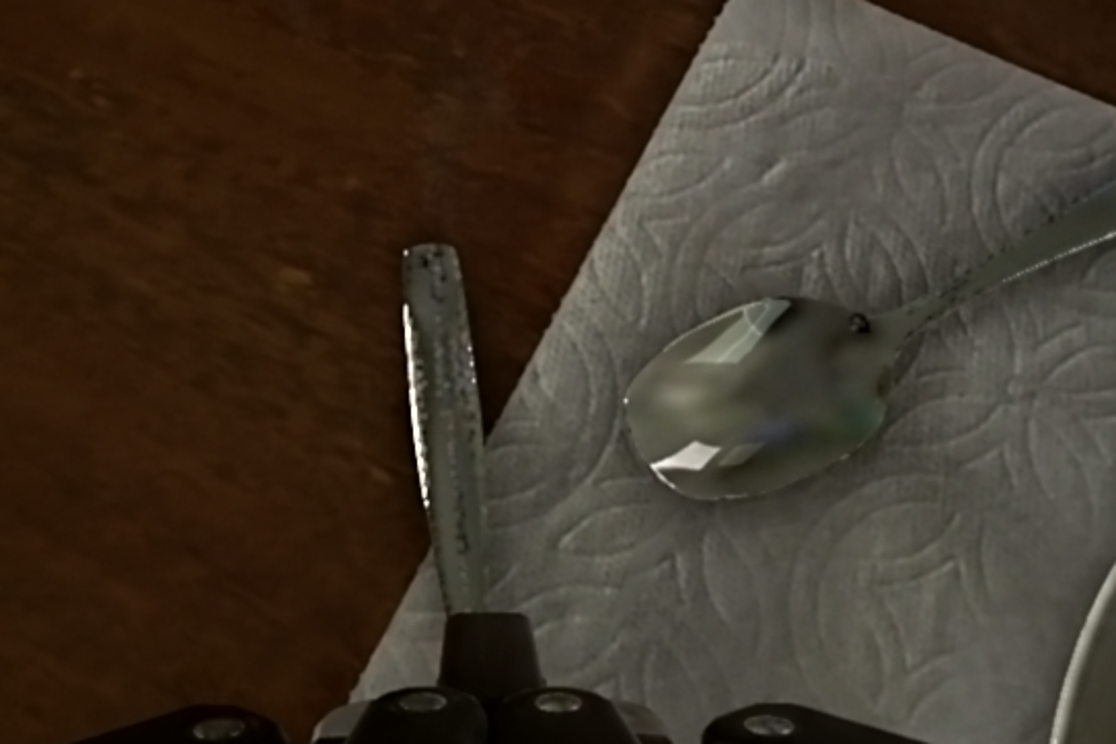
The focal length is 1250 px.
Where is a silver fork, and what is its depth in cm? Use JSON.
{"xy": [438, 278], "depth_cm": 28.1}
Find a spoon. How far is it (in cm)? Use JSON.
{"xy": [786, 364], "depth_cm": 27.2}
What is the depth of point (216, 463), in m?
0.271
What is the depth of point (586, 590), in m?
0.259
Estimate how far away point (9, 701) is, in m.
0.255
